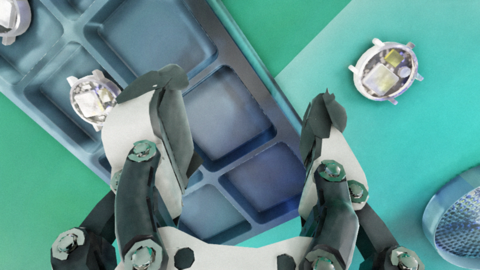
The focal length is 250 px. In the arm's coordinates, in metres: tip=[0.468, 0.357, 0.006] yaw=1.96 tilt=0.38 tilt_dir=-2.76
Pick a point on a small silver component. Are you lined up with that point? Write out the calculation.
Small silver component: at (387, 62)
Going straight down, the gripper lands at: (250, 82)
Offset right in the image ≈ 0.086 m
Offset up in the image ≈ 0.013 m
Image right, in the arm's axes = (cos(yaw), sin(yaw)) = (cos(1.96), sin(1.96)) = (-0.379, 0.925)
Image up, in the arm's axes = (-sin(yaw), cos(yaw)) = (-0.925, -0.379)
Move = offset right × image right + offset up × image up = 0.086 × (-0.379, 0.925) + 0.013 × (-0.925, -0.379) = (-0.045, 0.075) m
Goal = tip + move = (0.468, 0.357) + (-0.045, 0.075) = (0.423, 0.432) m
Length of the move = √((-0.045)² + 0.075²) = 0.087 m
Lined up (within 0.02 m)? 0.087 ≥ 0.02, so no
